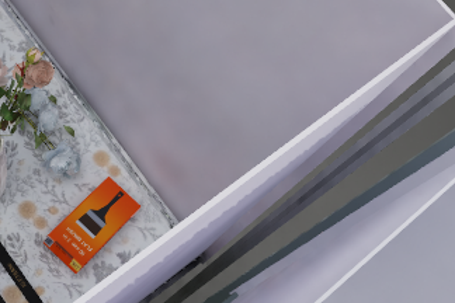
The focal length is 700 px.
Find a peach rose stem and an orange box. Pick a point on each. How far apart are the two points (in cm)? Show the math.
Peach rose stem: at (35, 69), depth ~ 113.1 cm
Orange box: at (99, 219), depth ~ 149.0 cm
Offset in the image plane ~ 29.4 cm
Depth offset = 149.0 - 113.1 = 35.9 cm
Straight-line distance = sqrt(offset in the image plane**2 + depth offset**2) = sqrt(29.4**2 + 35.9**2) = 46.4 cm
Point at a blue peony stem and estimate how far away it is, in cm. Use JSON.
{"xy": [52, 157], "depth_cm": 148.0}
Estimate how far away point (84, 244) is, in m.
1.461
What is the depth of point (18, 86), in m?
1.167
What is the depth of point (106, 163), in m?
1.575
